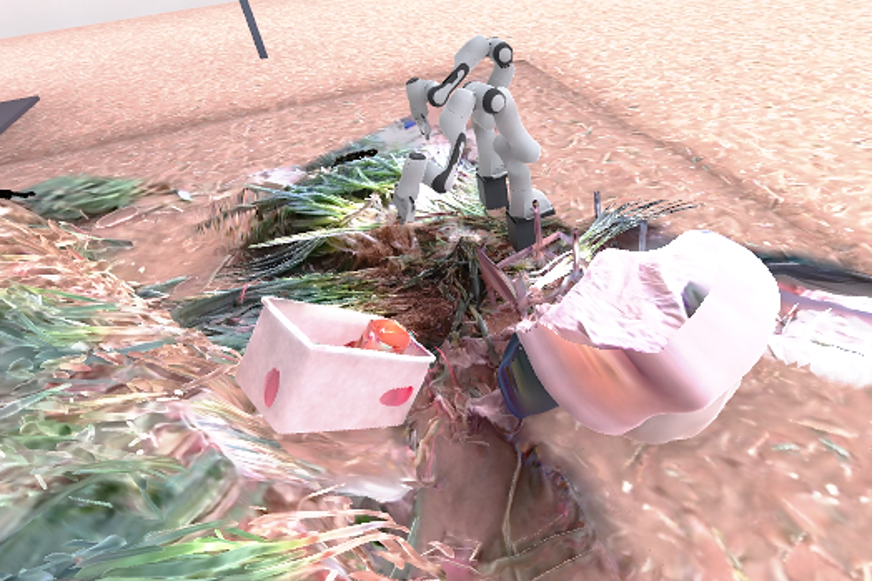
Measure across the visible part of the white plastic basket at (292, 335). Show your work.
Real size: about 58.6 cm
Edge pixels: (241, 358), (419, 390)
Apparent size = sqrt((419 - 241)^2 + (390 - 358)^2) = 181 px
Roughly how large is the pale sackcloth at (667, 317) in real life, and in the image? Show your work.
Real size: about 84.4 cm
Edge pixels: (572, 416), (739, 244)
Apparent size = sqrt((739 - 572)^2 + (416 - 244)^2) = 240 px
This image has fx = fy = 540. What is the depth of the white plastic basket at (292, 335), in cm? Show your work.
Depth = focal length * real size / apparent size = 540 * 58.6 / 181 = 174.8 cm
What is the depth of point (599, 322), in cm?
172.9
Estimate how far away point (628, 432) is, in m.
1.743
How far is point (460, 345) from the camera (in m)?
2.249
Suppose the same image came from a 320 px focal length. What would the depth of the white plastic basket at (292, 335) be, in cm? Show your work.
Depth = focal length * real size / apparent size = 320 * 58.6 / 181 = 103.6 cm
